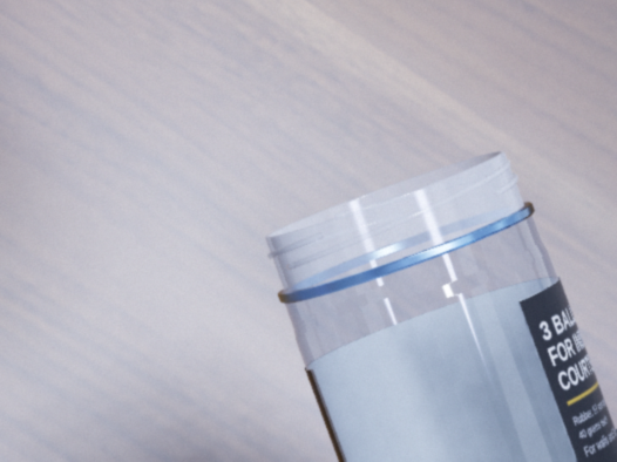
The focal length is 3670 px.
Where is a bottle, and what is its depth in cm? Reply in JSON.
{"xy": [458, 375], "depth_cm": 82.3}
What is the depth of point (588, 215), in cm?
107.1
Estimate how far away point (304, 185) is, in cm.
107.2
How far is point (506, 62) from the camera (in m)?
1.08
